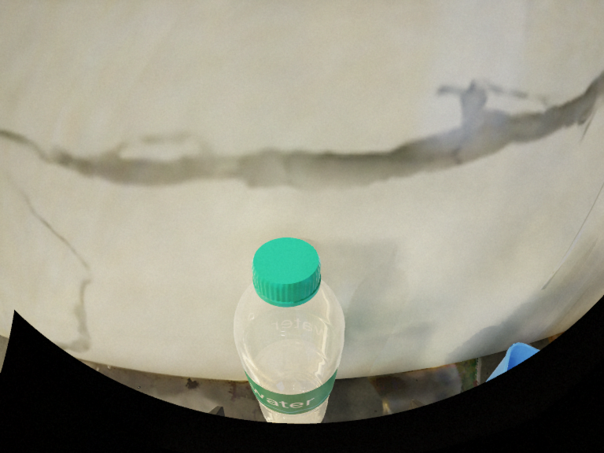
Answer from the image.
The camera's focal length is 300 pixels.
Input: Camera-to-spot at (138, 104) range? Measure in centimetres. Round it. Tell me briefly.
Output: Roughly 10 cm from the viewpoint.
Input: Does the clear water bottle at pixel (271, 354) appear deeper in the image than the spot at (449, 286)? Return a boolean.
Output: False
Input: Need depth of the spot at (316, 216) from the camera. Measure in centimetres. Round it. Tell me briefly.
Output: About 14 cm from the camera.
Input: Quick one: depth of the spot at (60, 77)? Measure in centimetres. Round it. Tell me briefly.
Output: Its depth is about 9 cm.
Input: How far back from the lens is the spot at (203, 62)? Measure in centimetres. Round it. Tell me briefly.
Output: Roughly 9 cm.
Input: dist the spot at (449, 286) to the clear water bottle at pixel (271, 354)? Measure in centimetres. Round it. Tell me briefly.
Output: My estimate is 13 cm.
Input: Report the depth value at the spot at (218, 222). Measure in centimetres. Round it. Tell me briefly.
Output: 14 cm or so.
